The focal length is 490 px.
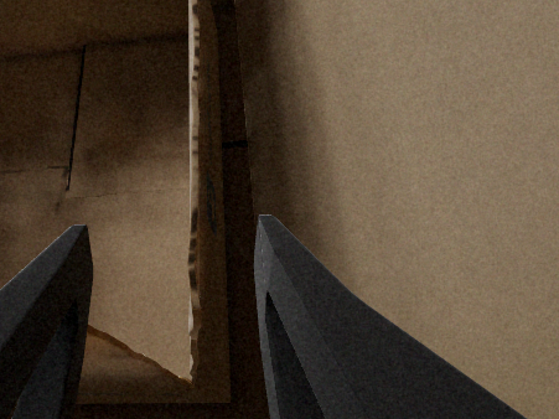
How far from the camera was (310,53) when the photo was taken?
0.278 m

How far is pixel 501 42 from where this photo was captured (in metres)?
0.224

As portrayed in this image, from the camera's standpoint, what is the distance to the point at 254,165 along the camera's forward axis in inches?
10.95

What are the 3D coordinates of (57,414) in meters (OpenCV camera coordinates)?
(-0.037, 0.034, 0.082)

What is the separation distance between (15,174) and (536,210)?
0.550m

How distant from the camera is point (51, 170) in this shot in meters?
0.561

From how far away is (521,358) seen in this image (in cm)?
19.4

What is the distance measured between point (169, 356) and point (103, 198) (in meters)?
0.188

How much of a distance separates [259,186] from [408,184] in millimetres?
79

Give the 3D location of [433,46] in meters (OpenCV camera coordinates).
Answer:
(0.069, -0.077, 0.240)

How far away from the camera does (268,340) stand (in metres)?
0.092

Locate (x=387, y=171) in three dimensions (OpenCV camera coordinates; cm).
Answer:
(4.6, -1.9, 23.6)

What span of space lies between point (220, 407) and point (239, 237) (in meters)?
0.160

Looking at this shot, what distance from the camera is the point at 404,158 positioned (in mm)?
233

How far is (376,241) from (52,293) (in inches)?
6.85

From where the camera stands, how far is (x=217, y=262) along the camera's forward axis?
45.9 centimetres

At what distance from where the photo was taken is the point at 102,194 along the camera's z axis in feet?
1.796
